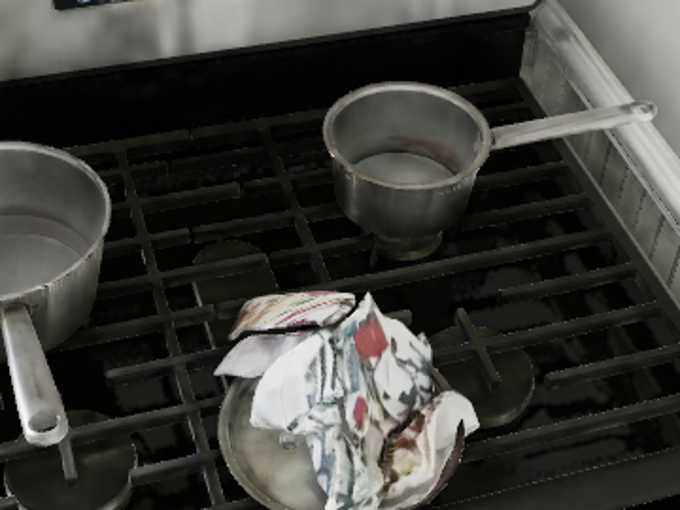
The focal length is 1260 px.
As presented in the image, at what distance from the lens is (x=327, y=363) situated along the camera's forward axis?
93.9 cm

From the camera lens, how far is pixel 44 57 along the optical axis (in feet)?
3.91

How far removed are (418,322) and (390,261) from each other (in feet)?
0.26

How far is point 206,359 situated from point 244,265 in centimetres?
11.6

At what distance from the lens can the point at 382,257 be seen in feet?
4.09

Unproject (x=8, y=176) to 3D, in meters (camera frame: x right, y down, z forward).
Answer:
(-0.293, -0.070, 1.120)

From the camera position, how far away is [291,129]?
1302mm

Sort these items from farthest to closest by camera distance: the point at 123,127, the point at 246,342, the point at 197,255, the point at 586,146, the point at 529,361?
the point at 586,146 > the point at 123,127 > the point at 197,255 > the point at 529,361 > the point at 246,342

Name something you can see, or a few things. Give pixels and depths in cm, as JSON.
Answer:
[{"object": "larger pot", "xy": [38, 227], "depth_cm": 113.3}, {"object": "smaller pot", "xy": [378, 146], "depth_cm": 125.7}, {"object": "white patterned cloth", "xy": [314, 374], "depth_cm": 94.7}]

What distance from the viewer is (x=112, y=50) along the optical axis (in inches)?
47.61

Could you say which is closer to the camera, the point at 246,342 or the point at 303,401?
the point at 303,401

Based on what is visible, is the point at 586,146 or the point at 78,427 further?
the point at 586,146

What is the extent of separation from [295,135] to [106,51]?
0.762ft

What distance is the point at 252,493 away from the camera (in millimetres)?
960

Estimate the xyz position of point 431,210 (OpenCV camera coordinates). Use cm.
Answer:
(8.3, -4.0, 114.8)

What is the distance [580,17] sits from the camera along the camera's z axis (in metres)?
1.47

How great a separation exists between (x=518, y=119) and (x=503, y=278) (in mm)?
224

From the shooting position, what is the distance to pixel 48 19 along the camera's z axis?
117.4cm
